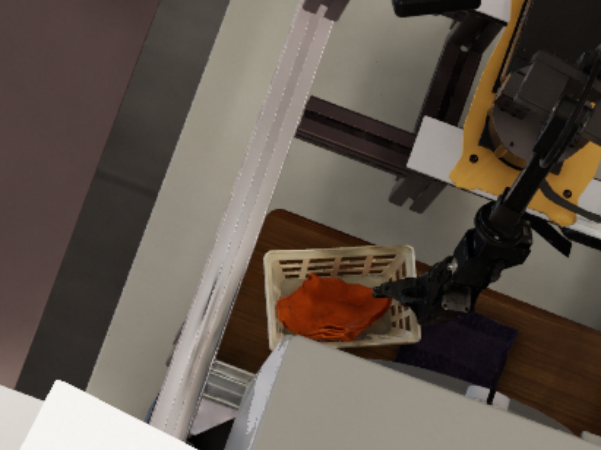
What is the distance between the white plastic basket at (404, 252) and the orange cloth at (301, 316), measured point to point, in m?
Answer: 0.12 meters
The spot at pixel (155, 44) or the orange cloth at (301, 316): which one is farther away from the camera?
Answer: the spot at pixel (155, 44)
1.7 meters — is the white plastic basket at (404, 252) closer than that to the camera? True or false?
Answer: false
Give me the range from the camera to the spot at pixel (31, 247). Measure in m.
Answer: 3.97 meters
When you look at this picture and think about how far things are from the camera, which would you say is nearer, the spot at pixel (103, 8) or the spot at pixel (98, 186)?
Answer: the spot at pixel (103, 8)
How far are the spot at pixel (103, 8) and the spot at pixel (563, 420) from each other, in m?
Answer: 0.65 meters
